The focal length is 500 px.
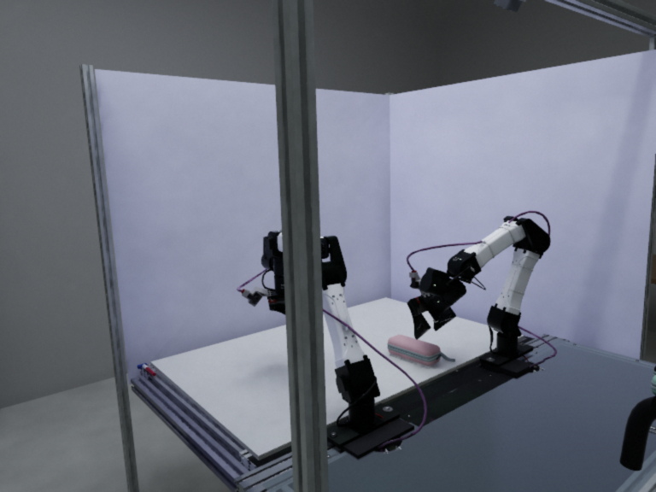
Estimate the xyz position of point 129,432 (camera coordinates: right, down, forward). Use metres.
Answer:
(-0.663, 0.623, 1.658)

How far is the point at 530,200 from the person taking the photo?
69.52 inches

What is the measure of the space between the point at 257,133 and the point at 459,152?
79.7cm

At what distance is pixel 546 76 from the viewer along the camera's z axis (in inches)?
65.72

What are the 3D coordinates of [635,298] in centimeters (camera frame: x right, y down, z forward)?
(95.4, 16.3, 154.0)

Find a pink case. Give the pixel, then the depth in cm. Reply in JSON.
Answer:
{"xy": [417, 347], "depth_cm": 154.6}

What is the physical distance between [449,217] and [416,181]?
0.756 ft

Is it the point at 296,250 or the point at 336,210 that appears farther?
the point at 336,210

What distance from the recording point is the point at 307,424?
715 mm

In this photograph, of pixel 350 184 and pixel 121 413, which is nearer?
pixel 121 413

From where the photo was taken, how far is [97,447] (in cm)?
252.4

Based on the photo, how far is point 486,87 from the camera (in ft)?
6.06

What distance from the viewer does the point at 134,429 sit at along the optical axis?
105.83 inches

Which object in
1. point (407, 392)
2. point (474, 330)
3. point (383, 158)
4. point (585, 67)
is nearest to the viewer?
point (407, 392)

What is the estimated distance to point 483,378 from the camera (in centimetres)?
143.2

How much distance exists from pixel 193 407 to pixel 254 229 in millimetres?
718

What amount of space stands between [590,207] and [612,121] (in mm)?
273

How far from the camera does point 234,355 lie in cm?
166.5
